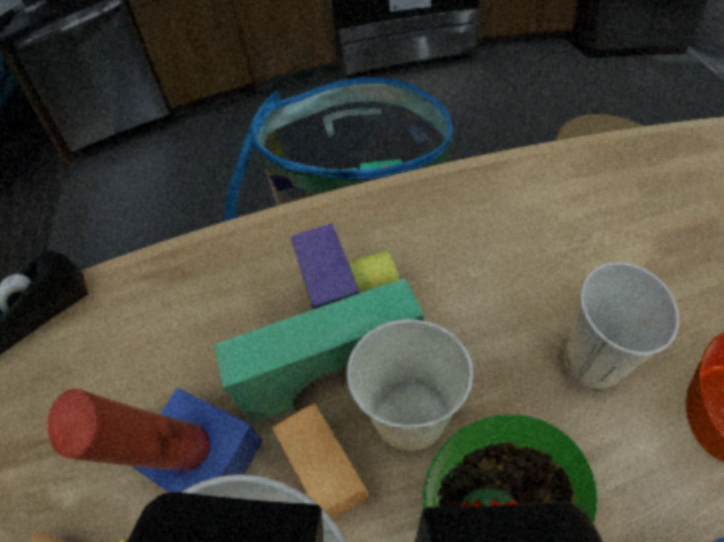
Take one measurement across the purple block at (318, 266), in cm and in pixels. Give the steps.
True span ≈ 3.7 cm
Opposite edges: (300, 273), (345, 258)
Span in pixels = √((345 − 300)² + (273 − 258)²) = 47 px
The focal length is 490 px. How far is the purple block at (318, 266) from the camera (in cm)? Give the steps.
Depth = focal length × true span ÷ span in pixels = 490 × 3.7 ÷ 47 = 38.6 cm
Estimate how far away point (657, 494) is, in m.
0.326
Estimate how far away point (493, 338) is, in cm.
41.5
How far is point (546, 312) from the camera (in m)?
0.423
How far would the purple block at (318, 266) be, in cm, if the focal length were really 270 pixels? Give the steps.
Depth = focal length × true span ÷ span in pixels = 270 × 3.7 ÷ 47 = 21.3 cm
